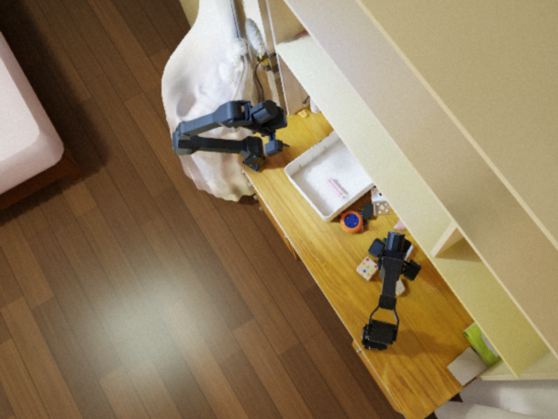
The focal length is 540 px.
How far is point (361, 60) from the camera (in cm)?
128.1
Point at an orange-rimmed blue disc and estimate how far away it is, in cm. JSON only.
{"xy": [352, 218], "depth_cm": 196.1}
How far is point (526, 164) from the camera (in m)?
0.862
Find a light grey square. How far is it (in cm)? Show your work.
Location: (467, 368)
Opposite edges: (454, 376), (479, 356)
Size in pixels = sqrt((479 - 454)^2 + (376 - 356)^2) = 32 px
True size ≈ 10.9 cm
Depth = focal length * true size / size in pixels = 540 * 10.9 / 32 = 183.9 cm
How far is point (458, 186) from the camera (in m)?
1.182
